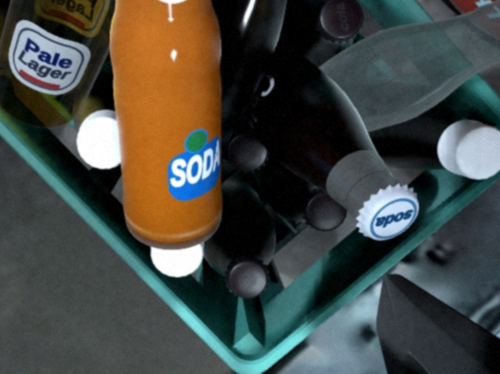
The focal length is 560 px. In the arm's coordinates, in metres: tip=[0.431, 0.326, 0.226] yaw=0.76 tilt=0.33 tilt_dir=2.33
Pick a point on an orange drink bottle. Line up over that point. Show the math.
Orange drink bottle: pixel (182, 191)
Spot straight below the gripper: (187, 160)
Error right in the image ≈ -0.003 m
Error up in the image ≈ -0.016 m
Image right, in the arm's axes = (cos(yaw), sin(yaw)) = (cos(0.76), sin(0.76)) = (0.725, 0.689)
Image up, in the arm's axes = (-sin(yaw), cos(yaw)) = (-0.689, 0.725)
Move = error right · image right + error up · image up = -0.003 · (0.725, 0.689) + (-0.016) · (-0.689, 0.725) = (0.009, -0.014) m
Goal = tip + move = (0.431, 0.326) + (0.009, -0.014) = (0.440, 0.312) m
Length of the move = √(0.009² + (-0.014)²) = 0.017 m
Already lined up (within 0.02 m)? 0.017 < 0.02, so yes
